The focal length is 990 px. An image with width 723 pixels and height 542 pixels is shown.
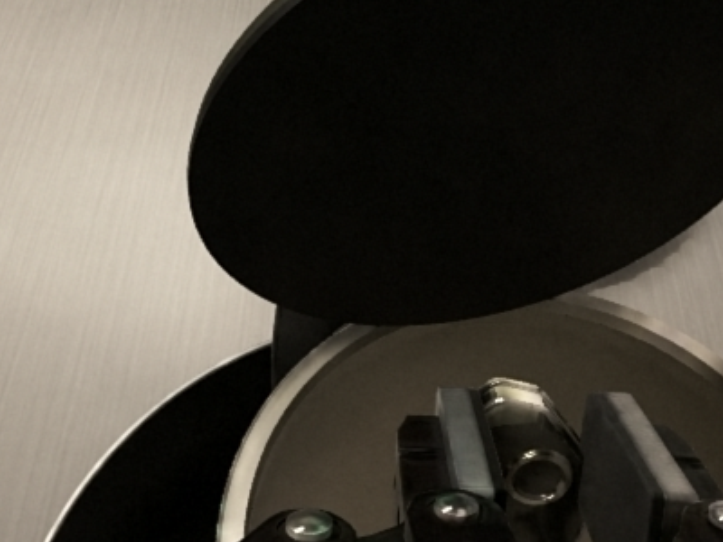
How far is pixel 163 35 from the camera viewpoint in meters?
0.614

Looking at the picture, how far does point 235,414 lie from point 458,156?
229 mm

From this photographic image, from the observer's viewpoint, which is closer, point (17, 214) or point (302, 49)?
point (302, 49)

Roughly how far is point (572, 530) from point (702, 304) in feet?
1.150

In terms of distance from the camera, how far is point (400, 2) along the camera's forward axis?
0.430ft

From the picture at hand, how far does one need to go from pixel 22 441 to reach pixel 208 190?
1.061ft

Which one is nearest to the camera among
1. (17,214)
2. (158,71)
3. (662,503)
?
(662,503)

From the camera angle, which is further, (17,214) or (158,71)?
(158,71)

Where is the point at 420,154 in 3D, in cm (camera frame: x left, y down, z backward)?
(-0.9, -1.9, -15.9)

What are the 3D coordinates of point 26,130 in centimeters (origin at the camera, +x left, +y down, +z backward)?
(19.0, -8.0, -55.9)

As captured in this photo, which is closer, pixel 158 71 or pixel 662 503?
pixel 662 503

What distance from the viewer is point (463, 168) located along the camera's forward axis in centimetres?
16.5

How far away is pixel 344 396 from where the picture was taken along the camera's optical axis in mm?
228

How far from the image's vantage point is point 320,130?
0.490 ft

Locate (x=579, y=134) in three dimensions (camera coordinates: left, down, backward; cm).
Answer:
(-3.6, -2.3, -16.3)

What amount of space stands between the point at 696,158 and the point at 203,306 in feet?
1.124

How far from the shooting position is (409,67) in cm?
14.2

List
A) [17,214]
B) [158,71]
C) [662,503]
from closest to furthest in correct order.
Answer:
[662,503] → [17,214] → [158,71]

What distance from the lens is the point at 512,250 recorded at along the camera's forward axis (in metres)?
0.189

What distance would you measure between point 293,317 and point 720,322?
0.878 feet

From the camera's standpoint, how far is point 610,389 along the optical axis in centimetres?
23.4

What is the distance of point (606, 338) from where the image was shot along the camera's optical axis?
0.701 ft

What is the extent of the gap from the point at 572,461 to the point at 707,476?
2.6 centimetres
